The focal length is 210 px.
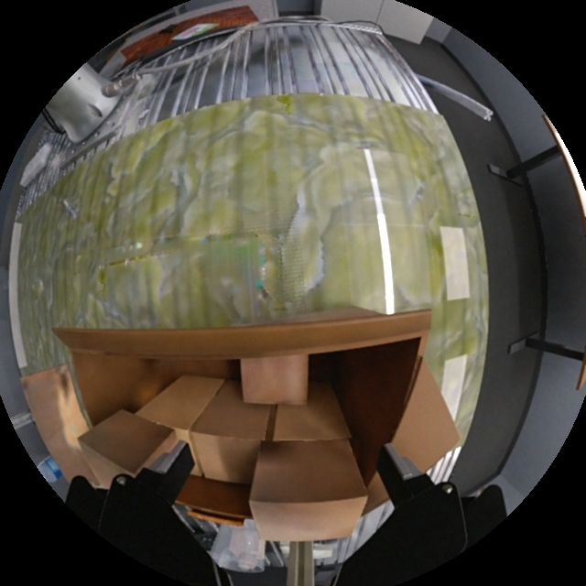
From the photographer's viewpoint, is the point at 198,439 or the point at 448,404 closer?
the point at 198,439

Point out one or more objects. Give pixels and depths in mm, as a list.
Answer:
- brown block [329, 484]: 81 mm

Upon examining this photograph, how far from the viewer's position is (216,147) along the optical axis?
22.6 cm

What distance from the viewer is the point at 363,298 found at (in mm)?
231

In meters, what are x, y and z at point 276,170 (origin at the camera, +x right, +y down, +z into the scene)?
(-0.020, -0.147, 0.227)

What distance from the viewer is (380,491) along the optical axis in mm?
86

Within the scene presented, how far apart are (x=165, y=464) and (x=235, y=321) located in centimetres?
17.7

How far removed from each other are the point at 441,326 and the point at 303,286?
191 millimetres

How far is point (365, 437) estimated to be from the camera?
0.387 ft

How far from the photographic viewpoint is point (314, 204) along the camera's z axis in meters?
0.228

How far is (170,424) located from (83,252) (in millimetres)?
320

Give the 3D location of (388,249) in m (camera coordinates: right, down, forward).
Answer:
(0.112, -0.051, 0.230)

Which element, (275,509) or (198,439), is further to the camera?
(198,439)

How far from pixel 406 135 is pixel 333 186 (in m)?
0.165

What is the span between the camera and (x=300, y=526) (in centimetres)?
6.9

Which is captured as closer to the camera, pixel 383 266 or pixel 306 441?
pixel 306 441

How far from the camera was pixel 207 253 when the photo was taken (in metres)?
0.229

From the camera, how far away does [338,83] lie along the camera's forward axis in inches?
8.83
